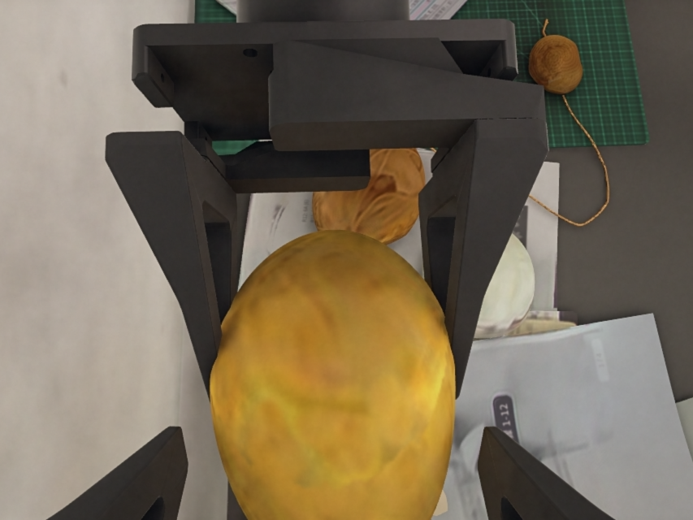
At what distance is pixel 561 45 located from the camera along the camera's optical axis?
16.78 inches

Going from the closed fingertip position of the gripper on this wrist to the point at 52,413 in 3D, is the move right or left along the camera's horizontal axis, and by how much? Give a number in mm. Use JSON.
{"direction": "left", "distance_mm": 153}

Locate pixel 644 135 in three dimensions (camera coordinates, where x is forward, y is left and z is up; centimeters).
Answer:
(43.6, -29.3, 12.3)

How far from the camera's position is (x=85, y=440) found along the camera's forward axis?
10.14 inches

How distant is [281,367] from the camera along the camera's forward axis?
102mm

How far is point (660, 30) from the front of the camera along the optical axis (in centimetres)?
46.2

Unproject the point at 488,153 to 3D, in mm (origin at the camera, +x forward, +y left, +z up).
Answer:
(110, -35, 27)

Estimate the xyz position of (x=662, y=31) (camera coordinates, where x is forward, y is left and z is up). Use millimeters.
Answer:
(462, -329, 238)

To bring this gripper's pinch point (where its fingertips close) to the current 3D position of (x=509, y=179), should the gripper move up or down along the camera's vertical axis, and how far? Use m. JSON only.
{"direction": "up", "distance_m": 0.066}

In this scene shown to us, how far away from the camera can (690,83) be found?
0.451m

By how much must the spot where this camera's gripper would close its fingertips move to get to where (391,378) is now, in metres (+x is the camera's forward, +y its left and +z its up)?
(-0.007, -0.014, 0.018)

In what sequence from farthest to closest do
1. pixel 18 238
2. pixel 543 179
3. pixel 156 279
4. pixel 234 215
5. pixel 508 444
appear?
1. pixel 543 179
2. pixel 156 279
3. pixel 18 238
4. pixel 234 215
5. pixel 508 444

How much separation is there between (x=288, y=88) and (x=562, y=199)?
1.271 ft

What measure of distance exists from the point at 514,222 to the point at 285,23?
7.8 centimetres

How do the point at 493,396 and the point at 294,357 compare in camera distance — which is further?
the point at 493,396

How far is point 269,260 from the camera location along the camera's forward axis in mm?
162

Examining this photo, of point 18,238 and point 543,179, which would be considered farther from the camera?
point 543,179

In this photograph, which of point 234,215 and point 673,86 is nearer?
point 234,215

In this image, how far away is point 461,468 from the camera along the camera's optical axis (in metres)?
0.358

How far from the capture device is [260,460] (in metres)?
0.090

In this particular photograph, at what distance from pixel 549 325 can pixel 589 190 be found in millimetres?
140

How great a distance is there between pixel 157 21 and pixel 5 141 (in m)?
0.237

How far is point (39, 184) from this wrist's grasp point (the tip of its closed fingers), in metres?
0.212

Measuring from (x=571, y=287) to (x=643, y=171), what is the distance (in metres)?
0.140

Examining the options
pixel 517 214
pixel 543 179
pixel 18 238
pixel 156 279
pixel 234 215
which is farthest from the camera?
pixel 543 179

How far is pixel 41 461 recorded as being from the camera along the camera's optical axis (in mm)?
219

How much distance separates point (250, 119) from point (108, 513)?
0.124m
